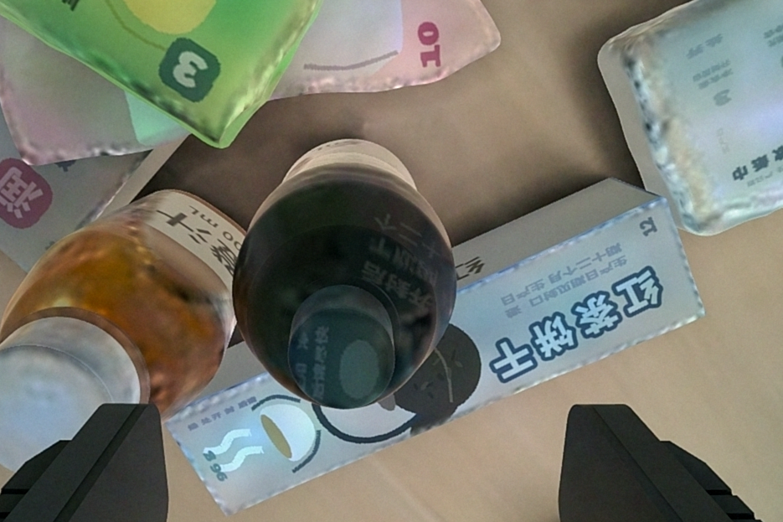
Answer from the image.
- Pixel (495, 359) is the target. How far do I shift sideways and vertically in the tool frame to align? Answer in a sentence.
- The gripper should go 5.7 centimeters to the right and 5.4 centimeters down.
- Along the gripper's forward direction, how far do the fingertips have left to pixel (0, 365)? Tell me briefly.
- 6.1 centimeters from the fingertips.
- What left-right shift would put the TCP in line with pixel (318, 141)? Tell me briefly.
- I'd say 1.8 centimeters to the left.
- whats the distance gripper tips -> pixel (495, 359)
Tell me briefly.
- Around 16.7 centimeters, I'd say.
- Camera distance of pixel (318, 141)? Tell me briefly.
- That's 27.2 centimeters.
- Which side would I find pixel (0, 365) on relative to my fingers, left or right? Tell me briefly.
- Left!
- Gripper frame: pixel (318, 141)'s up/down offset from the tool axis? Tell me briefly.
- Offset is 3.1 centimeters up.
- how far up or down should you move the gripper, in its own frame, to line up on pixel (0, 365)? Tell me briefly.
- Shift 1.4 centimeters down.
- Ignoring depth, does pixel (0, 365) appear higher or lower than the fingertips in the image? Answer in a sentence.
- Pixel (0, 365) is higher in the image.
